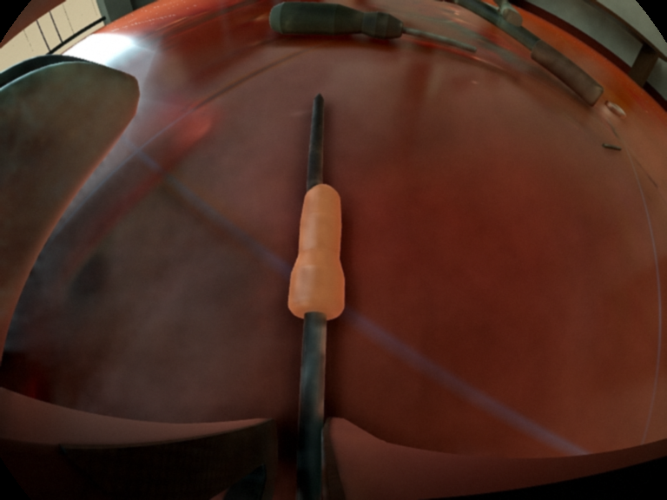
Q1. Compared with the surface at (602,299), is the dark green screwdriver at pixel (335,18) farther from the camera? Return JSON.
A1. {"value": true}

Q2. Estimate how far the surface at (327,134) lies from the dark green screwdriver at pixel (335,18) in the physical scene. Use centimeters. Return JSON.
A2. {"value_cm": 16.0}

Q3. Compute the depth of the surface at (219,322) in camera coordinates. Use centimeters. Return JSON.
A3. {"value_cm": 7.5}

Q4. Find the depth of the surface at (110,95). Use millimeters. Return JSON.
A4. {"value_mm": 64}

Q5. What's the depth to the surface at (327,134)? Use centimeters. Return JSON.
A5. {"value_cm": 11.7}

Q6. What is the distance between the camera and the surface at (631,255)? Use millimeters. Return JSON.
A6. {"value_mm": 88}

